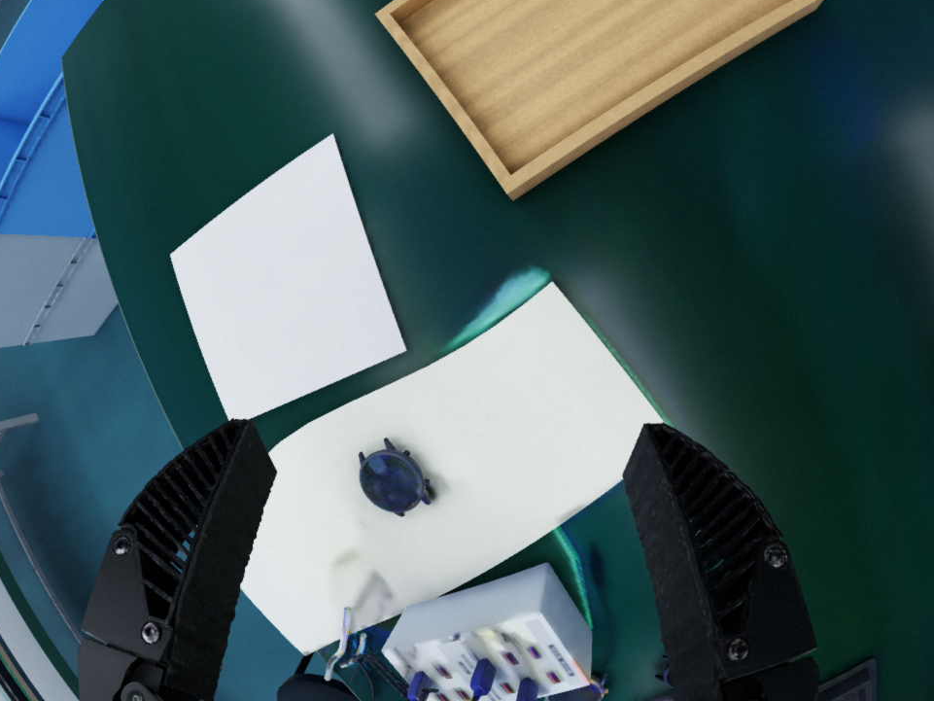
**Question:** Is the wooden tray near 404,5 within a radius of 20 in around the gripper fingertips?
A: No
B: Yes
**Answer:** B

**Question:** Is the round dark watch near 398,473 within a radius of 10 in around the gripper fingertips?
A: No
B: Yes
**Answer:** B

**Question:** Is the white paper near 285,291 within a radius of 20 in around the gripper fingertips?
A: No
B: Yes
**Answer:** B

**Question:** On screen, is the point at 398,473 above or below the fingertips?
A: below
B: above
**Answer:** A

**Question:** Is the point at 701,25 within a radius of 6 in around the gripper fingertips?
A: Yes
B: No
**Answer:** B

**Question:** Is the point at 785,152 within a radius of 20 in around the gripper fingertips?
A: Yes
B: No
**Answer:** A

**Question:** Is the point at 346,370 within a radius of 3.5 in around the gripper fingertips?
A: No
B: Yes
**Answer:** A

